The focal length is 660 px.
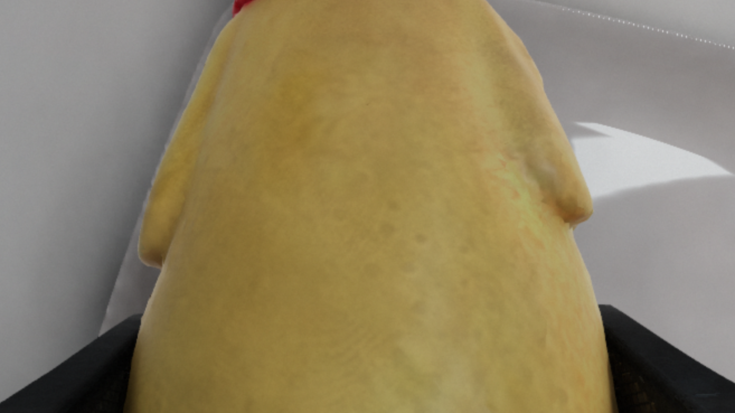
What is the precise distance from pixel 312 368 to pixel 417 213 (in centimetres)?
2.5

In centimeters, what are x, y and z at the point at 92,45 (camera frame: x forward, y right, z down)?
(20.5, -8.5, -5.0)

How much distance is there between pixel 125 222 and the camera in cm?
19.5

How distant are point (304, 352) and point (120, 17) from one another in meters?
0.164

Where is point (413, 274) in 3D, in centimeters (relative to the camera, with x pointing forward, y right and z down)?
(8.4, 0.6, 0.9)

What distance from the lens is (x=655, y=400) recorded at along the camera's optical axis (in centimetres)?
9.1

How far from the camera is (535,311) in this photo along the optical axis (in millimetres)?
87

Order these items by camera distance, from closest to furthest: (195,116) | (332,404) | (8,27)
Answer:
(332,404), (195,116), (8,27)

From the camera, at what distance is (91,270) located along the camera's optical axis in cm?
19.2

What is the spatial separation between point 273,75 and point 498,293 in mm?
50

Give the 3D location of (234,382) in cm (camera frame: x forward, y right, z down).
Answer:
(8.0, -1.6, 2.1)

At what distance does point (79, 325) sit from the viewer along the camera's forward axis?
0.622 feet

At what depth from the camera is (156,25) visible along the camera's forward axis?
0.206 metres

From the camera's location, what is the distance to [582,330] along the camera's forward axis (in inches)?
3.68

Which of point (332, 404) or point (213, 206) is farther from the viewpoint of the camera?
point (213, 206)

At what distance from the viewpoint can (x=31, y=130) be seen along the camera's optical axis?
200 mm

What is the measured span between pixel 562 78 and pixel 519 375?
5.15 inches

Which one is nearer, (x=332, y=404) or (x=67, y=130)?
(x=332, y=404)

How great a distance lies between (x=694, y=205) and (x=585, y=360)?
0.389 ft

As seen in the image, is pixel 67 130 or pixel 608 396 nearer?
pixel 608 396

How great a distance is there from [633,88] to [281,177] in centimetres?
13.6

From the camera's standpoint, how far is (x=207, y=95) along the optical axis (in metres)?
0.121

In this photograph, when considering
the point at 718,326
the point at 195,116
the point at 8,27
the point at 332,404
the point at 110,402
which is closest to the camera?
the point at 332,404
